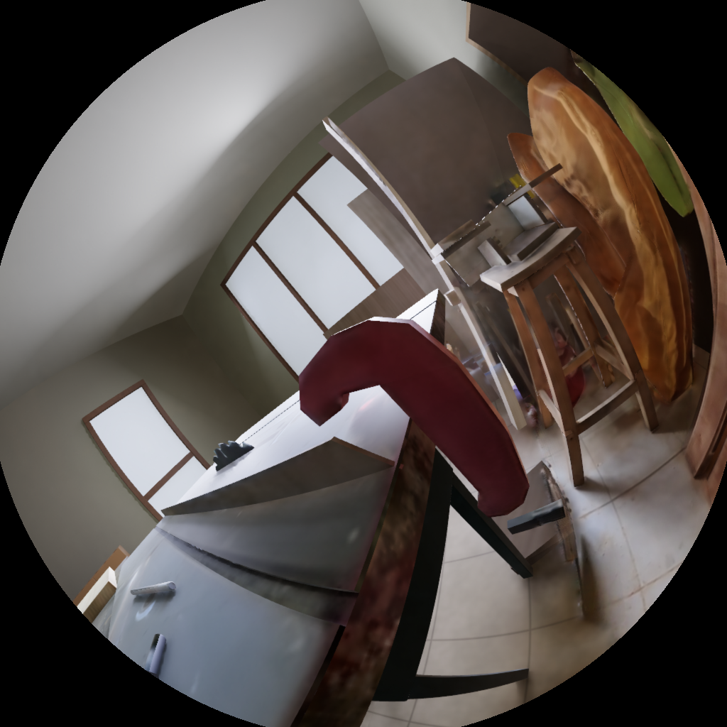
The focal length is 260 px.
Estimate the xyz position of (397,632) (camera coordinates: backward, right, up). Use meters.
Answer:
(-0.163, 0.036, -0.280)

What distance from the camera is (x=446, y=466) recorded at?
421 mm

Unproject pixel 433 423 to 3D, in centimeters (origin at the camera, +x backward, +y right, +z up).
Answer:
(-9.0, 2.5, -2.2)

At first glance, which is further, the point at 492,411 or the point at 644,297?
the point at 644,297

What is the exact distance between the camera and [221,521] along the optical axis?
129mm

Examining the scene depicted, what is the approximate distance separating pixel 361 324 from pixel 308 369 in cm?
3.0

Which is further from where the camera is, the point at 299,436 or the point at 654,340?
the point at 654,340

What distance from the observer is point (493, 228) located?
78.0 cm

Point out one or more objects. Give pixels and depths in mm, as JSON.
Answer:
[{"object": "orange-brown slab", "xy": [643, 308], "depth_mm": 479}]

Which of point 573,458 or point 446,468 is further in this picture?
point 573,458

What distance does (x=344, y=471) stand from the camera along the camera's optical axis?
0.079 m

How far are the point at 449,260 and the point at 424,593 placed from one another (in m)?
0.955

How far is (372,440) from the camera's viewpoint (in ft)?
0.318

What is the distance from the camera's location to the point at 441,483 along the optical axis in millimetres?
378

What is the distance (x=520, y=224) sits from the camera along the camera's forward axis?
2.428 feet

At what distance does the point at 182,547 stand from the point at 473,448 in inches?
8.79

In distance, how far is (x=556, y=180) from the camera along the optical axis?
63.9 centimetres

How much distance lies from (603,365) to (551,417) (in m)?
0.346
